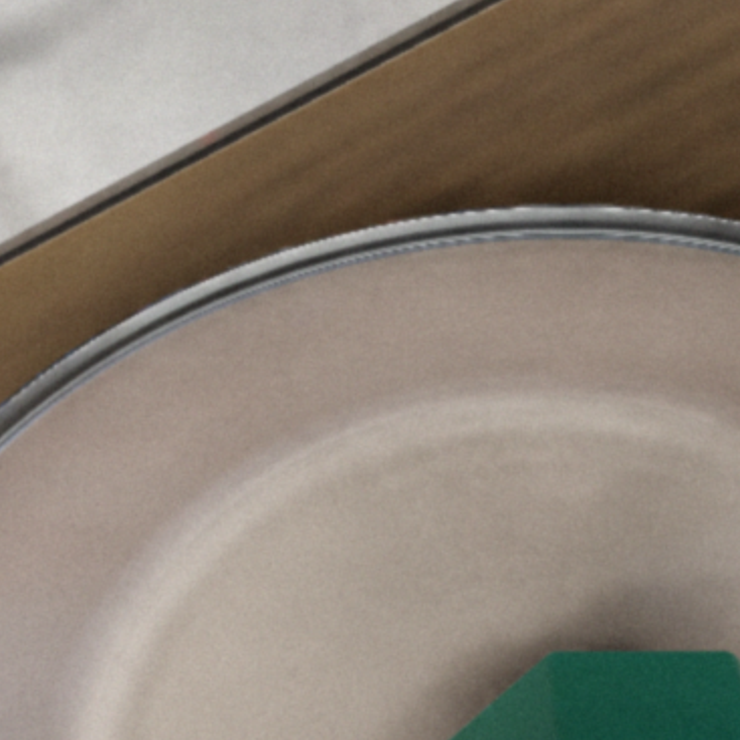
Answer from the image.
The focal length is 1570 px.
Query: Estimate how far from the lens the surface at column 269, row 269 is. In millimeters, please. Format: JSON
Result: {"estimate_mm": 119}
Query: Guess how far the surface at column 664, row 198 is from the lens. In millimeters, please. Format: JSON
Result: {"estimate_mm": 140}
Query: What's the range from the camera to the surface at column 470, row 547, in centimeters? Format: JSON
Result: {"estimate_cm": 15.0}
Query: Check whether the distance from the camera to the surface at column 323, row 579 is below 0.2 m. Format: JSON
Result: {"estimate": true}
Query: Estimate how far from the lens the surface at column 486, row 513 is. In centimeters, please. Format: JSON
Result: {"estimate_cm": 14.9}
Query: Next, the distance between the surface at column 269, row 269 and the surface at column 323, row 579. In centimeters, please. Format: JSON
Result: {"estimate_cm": 4.4}
